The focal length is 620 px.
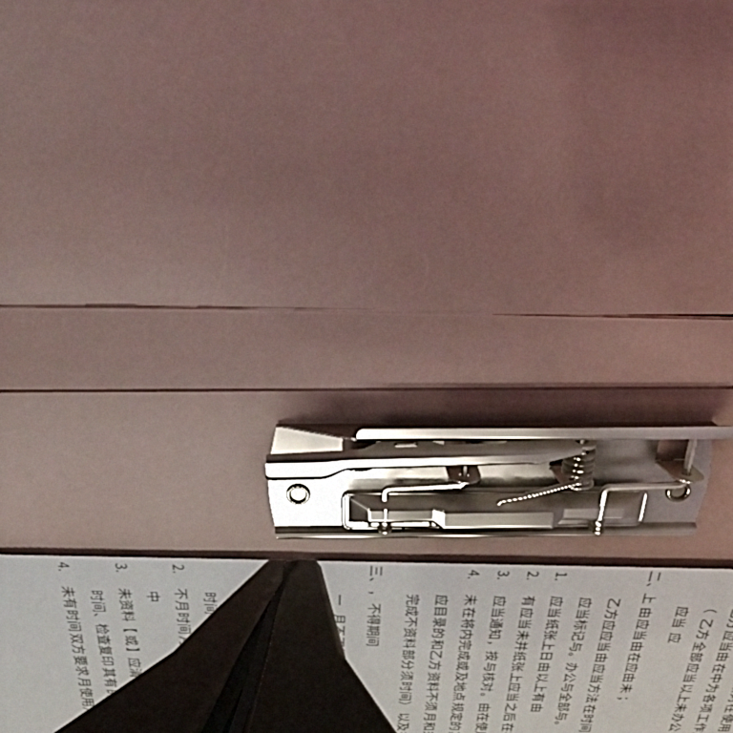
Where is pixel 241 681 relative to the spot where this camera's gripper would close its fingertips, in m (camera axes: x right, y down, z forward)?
(0.000, -0.007, -0.039)

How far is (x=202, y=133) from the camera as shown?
4.46 inches

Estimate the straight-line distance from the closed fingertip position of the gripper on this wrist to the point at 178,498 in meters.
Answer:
0.06

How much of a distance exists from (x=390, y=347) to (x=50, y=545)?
0.310 feet

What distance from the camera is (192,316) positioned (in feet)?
0.42

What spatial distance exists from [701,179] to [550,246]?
0.099 feet

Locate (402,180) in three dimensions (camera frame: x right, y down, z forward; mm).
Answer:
(7, -35, 117)

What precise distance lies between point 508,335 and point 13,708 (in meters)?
0.16

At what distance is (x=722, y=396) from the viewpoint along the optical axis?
136 mm

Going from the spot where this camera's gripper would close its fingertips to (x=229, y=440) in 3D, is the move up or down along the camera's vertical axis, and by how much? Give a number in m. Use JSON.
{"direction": "up", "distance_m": 0.020}

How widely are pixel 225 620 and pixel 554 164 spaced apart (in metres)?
0.10

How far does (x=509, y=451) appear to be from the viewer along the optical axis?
0.13 meters

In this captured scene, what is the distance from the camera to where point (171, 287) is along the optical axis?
125 mm

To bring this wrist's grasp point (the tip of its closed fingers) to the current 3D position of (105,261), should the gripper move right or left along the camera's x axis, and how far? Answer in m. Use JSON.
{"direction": "left", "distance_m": 0.040}

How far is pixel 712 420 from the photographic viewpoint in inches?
5.42

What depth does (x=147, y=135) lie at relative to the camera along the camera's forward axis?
0.11m

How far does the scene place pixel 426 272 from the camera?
12.4 cm

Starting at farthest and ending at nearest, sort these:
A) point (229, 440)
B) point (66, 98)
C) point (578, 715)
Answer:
point (578, 715) → point (229, 440) → point (66, 98)

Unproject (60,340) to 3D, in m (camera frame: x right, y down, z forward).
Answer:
(-0.063, -0.005, 0.129)

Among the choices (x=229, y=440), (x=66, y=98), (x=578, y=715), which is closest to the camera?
(x=66, y=98)

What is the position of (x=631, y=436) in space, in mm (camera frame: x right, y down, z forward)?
(54, 14, 128)

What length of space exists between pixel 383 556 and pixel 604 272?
0.08 meters

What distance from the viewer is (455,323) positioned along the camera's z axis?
0.13 meters

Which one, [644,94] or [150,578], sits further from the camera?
[150,578]

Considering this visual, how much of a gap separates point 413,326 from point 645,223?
0.161 feet

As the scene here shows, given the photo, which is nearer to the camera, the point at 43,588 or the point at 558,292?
the point at 558,292

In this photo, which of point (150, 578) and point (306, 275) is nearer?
point (306, 275)
